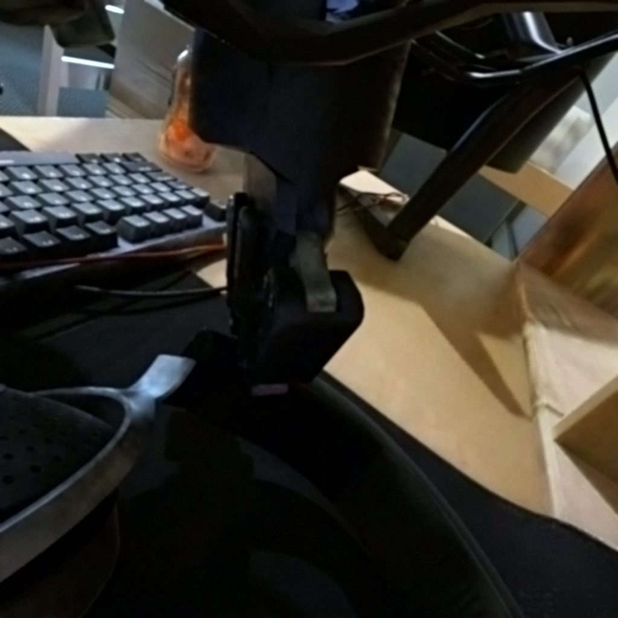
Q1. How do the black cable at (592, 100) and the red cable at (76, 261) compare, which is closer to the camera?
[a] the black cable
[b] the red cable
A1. [b]

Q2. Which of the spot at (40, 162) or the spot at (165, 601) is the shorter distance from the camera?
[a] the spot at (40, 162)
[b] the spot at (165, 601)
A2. [b]

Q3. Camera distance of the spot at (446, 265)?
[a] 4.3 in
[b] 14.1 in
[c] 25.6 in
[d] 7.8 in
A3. [c]

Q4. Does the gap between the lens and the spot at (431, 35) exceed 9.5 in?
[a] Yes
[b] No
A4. [b]

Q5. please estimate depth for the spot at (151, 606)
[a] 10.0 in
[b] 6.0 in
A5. [b]

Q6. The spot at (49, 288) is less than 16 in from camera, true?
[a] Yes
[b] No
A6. [a]

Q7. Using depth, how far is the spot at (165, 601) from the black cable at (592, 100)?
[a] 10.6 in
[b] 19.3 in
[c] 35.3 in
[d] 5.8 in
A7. [b]

